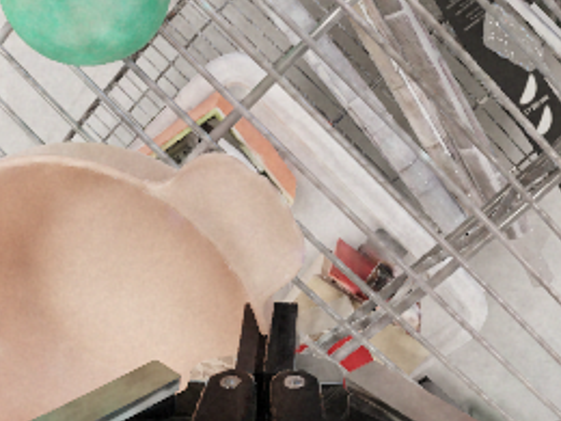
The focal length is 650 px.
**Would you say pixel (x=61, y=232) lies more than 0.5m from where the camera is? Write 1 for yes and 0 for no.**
0

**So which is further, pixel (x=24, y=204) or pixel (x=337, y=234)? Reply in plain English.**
Pixel (x=337, y=234) is further.

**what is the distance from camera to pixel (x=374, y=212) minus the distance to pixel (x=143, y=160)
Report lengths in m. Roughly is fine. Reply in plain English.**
That's about 0.53m.

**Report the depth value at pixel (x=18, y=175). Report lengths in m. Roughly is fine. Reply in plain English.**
Depth: 0.20m.

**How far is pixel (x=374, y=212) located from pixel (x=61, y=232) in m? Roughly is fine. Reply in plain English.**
Straight line: 0.52m.

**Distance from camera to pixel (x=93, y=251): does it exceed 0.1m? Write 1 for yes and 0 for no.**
1

